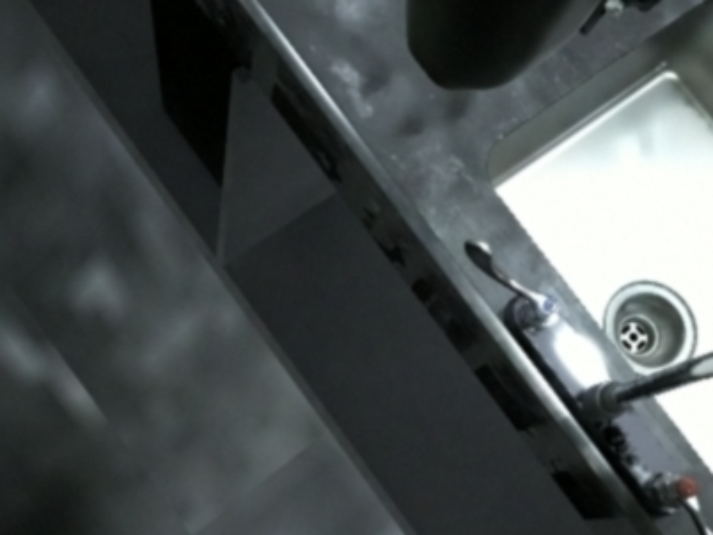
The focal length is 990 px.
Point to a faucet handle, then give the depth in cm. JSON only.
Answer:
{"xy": [552, 309], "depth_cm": 90.1}

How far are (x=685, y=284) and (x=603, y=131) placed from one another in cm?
20.9

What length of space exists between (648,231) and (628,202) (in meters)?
0.04

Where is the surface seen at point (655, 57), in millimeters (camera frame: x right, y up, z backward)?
(373, 262, -1215)

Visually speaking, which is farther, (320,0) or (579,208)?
(579,208)

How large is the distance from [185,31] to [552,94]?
1.848 feet

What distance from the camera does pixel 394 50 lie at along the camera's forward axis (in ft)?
3.34

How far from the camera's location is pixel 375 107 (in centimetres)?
99.8

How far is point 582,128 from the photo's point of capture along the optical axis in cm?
119.0

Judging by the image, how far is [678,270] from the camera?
46.02 inches

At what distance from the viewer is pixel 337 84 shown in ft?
3.27

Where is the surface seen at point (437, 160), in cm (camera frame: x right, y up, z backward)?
(8.2, 10.9, -99.4)

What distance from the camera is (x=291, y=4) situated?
1013mm

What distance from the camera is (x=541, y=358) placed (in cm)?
93.3

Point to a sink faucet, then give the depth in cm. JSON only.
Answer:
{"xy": [697, 367], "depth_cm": 72.9}

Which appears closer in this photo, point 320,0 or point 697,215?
point 320,0

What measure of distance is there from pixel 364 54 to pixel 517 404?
387 millimetres

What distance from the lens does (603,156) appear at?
118.8 centimetres
